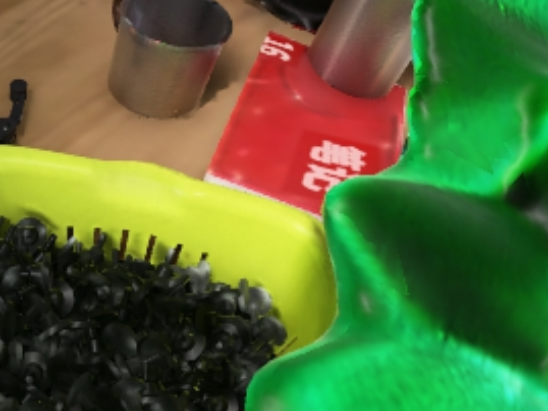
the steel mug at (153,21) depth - 35.1cm.
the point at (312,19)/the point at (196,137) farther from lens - The point at (312,19).
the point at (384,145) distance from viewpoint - 39.6cm.
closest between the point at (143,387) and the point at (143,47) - The point at (143,387).
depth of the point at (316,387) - 7.4cm.
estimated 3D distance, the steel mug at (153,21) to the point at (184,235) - 16.9cm.
